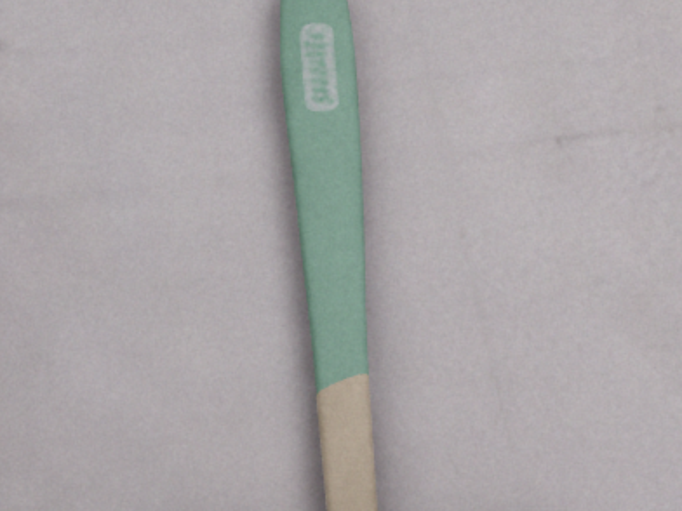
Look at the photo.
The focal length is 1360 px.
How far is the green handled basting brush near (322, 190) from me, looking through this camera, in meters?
0.271 m.
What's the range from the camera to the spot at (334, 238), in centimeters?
26.5 cm.
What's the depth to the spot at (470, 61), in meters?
0.298 m.
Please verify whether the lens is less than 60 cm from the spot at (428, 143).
Yes.
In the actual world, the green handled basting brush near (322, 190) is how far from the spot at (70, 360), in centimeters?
6.0 cm.
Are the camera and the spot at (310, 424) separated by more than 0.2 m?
Yes.
